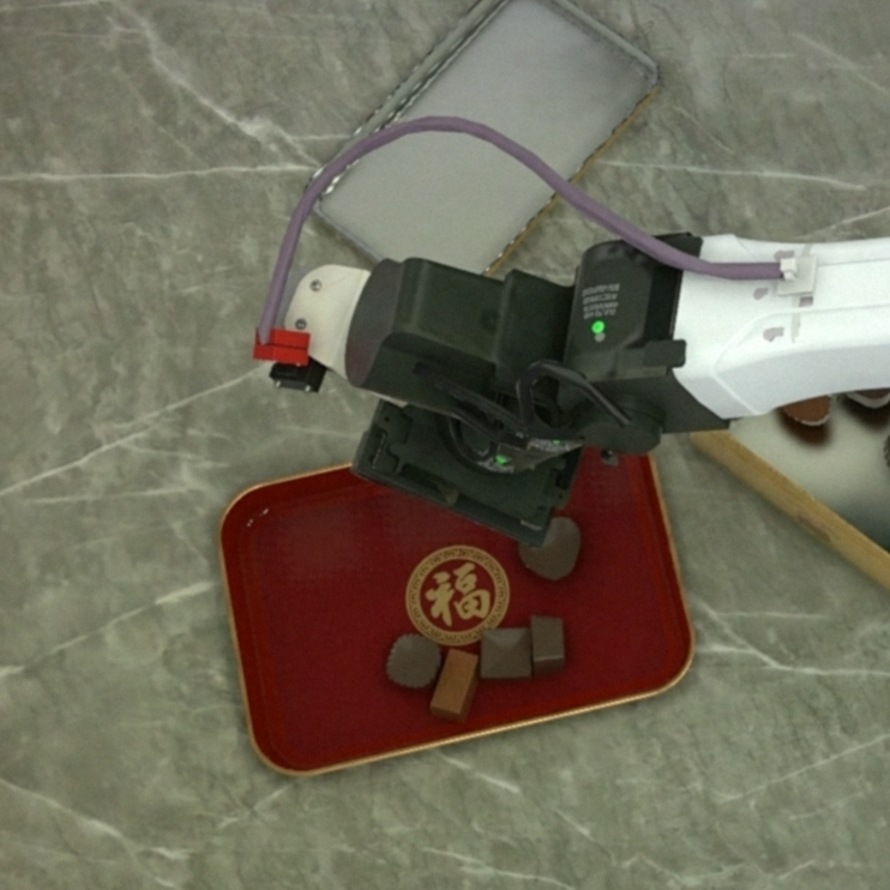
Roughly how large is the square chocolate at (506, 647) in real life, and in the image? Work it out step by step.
True span ≈ 2.8 cm
Endpoints: (506, 628), (506, 682)
Span in the image = 682 - 628 = 54 px
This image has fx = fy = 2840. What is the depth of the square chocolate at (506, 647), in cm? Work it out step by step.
Depth = focal length · true span / span in the image = 2840 · 2.8 / 54 = 147.3 cm
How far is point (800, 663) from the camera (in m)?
1.50
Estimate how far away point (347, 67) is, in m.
1.66
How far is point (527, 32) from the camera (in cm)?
165.6
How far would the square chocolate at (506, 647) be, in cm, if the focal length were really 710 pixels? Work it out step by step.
Depth = focal length · true span / span in the image = 710 · 2.8 / 54 = 36.8 cm
